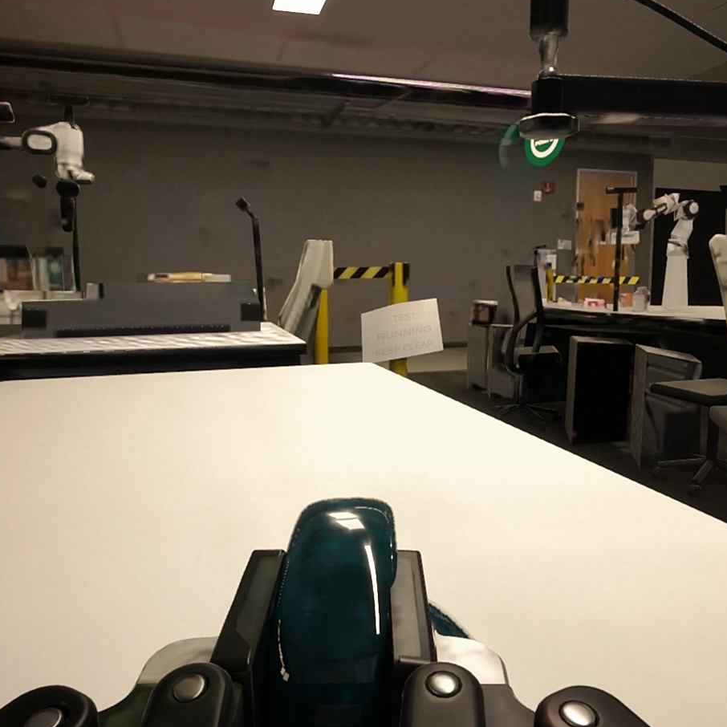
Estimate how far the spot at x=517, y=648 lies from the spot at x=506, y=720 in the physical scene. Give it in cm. 26.1 cm
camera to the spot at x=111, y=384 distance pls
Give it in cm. 120.9 cm
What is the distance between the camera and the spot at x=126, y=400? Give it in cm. 105.1 cm
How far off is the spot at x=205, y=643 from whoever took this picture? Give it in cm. 11.2 cm
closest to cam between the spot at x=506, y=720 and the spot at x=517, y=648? The spot at x=506, y=720
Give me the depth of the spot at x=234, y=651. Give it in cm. 10.6 cm
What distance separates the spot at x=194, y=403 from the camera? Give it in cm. 101.3 cm
